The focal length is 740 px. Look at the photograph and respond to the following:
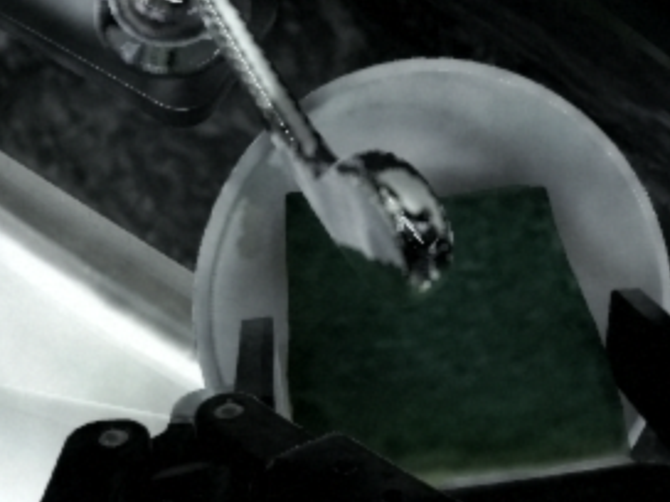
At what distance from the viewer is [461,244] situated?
18.8 centimetres

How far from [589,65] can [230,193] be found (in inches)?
4.96

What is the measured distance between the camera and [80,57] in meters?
0.197

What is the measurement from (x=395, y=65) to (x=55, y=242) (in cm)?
22.3

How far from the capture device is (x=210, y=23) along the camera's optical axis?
154 mm

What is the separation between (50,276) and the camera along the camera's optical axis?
338 millimetres

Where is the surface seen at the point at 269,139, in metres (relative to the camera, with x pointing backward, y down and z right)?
(-0.163, -0.025, -0.015)

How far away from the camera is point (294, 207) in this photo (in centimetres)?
18.8

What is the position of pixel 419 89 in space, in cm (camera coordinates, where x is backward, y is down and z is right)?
(-17.9, -4.0, 2.1)

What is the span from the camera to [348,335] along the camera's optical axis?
167 mm

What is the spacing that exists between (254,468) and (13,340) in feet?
0.904

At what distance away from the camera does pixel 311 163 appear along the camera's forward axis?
14.3cm

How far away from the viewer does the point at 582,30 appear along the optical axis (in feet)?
0.668

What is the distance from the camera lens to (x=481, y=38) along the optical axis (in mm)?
237

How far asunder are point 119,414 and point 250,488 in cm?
24.5

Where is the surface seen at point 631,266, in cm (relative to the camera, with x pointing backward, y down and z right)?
(-18.5, 0.4, 7.9)
